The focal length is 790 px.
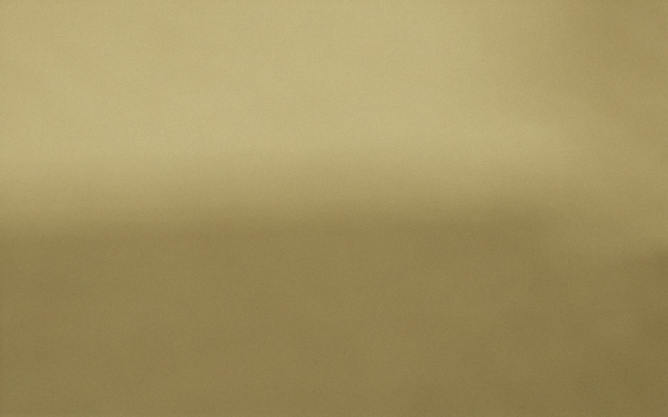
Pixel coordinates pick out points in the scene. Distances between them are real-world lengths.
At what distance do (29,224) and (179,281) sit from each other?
0.012 metres

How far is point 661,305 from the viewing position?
5.3 cm

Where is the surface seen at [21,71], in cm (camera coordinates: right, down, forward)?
(-2.4, -1.0, 6.0)

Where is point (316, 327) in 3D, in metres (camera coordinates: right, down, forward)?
(-0.001, 0.008, 0.052)

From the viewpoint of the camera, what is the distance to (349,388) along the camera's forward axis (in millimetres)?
50

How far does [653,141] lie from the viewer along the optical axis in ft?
0.188

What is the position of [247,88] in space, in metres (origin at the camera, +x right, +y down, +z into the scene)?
(-0.006, -0.009, 0.059)

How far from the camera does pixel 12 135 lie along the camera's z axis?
5.8 centimetres

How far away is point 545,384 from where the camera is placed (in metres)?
0.050

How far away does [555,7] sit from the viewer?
62 mm

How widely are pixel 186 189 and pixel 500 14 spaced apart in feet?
0.092

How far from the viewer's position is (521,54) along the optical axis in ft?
0.198

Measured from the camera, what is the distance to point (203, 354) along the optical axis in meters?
0.051

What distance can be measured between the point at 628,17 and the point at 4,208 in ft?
0.161

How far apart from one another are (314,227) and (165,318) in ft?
0.039

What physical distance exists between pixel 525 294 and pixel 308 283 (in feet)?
0.048

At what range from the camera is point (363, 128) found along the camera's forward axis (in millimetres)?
58
